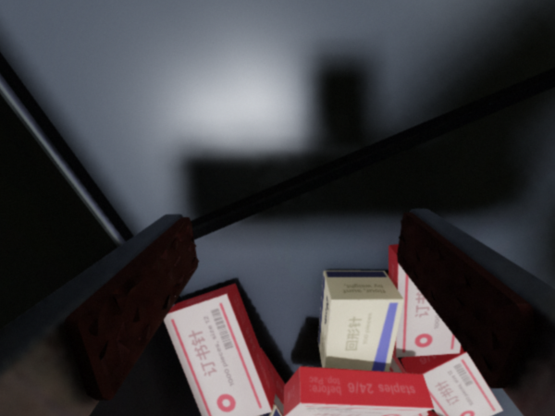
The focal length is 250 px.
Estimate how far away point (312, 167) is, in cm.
12.4
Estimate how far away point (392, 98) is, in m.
0.12
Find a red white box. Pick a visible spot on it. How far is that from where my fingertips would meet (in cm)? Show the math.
Where the fingertips would meet: at (297, 240), depth ~ 7.5 cm
Red white box: at (332, 397), depth ~ 11.5 cm
Forward = object depth - fingertip depth = 11.5 - 7.5 = 4.0 cm
Right of the fingertips ~ 1.6 cm
Down from the fingertips ~ 7.9 cm
Distance = sqrt(forward**2 + right**2 + down**2) = sqrt(4.0**2 + 1.6**2 + 7.9**2) = 9.0 cm
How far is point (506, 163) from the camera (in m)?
0.13
